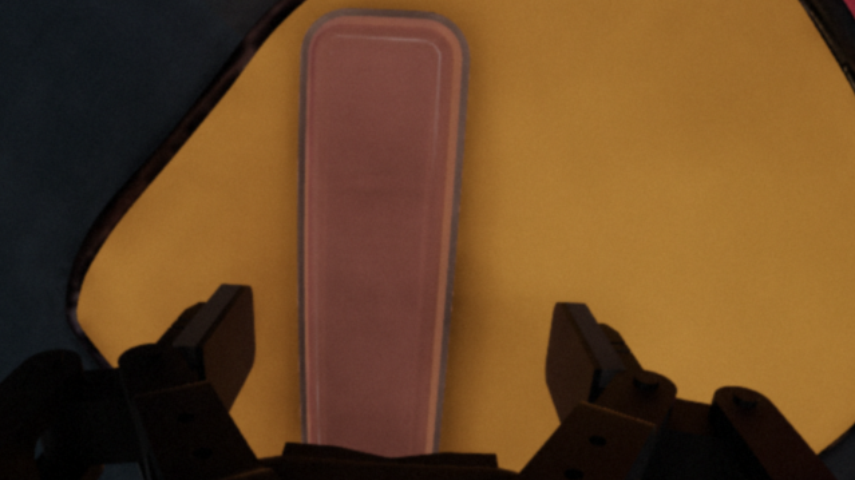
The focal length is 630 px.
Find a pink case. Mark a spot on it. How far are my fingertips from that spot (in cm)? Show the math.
Where the fingertips would meet: at (401, 327), depth ~ 15.3 cm
Pink case: at (387, 167), depth ~ 17.5 cm
Forward = object depth - fingertip depth = 17.5 - 15.3 = 2.2 cm
Right of the fingertips ~ -0.4 cm
Down from the fingertips ~ -4.3 cm
Distance = sqrt(forward**2 + right**2 + down**2) = sqrt(2.2**2 + (-0.4)**2 + (-4.3)**2) = 4.8 cm
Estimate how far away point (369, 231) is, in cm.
18.1
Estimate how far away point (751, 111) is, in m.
0.192
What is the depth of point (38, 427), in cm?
8.6
